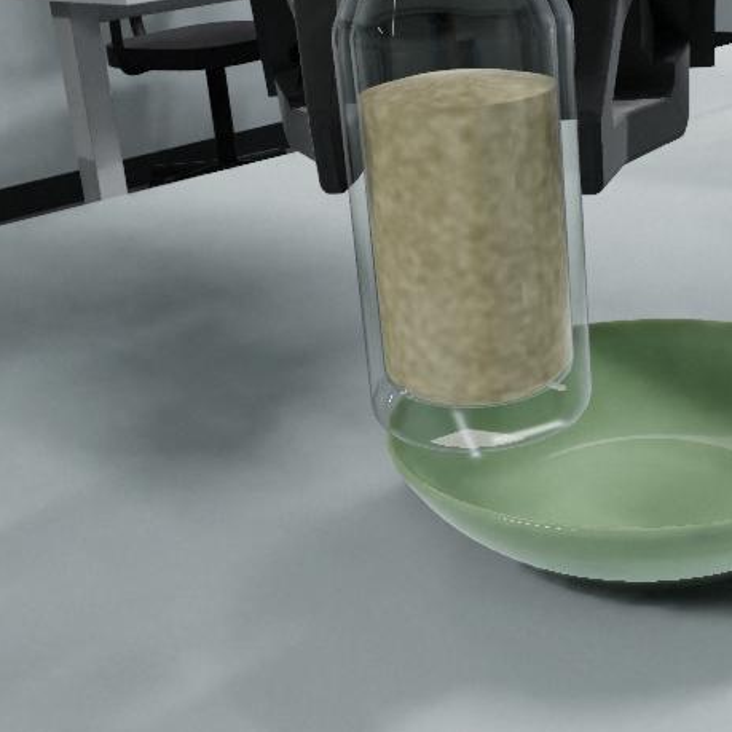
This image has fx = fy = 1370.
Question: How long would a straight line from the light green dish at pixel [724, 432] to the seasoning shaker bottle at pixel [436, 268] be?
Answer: 10 cm.

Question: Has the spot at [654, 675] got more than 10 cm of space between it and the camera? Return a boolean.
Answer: True

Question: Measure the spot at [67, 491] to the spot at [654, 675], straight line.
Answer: 15 cm.

